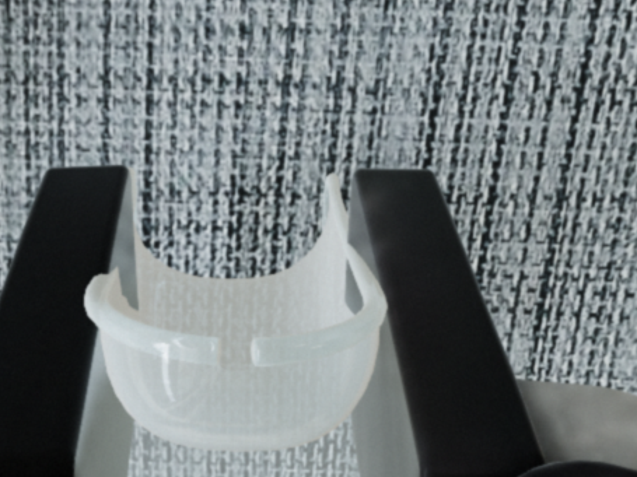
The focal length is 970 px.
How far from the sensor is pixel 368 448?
75 millimetres

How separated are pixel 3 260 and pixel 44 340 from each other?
108mm

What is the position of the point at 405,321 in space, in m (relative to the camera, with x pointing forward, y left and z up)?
(0.064, -0.006, -0.005)

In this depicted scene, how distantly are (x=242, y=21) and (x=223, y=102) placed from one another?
13mm

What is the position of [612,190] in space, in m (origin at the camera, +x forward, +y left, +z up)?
(0.166, -0.049, 0.008)

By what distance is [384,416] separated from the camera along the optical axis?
67 millimetres

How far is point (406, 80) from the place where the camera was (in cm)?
15.6

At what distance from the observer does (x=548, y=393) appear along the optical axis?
0.063 meters

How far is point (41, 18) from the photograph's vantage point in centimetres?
14.7

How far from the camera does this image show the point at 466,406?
58 millimetres

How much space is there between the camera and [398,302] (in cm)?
6.6

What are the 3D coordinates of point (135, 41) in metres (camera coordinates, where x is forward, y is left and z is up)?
(0.150, 0.029, 0.031)

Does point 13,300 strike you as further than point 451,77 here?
No

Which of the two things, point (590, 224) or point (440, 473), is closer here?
point (440, 473)

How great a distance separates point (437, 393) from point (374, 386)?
0.014 meters

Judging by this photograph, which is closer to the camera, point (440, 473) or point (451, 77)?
point (440, 473)

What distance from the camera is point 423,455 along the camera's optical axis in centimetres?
5.4

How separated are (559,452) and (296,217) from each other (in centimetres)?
10.8

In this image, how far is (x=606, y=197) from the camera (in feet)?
0.545

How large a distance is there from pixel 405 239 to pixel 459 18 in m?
0.088
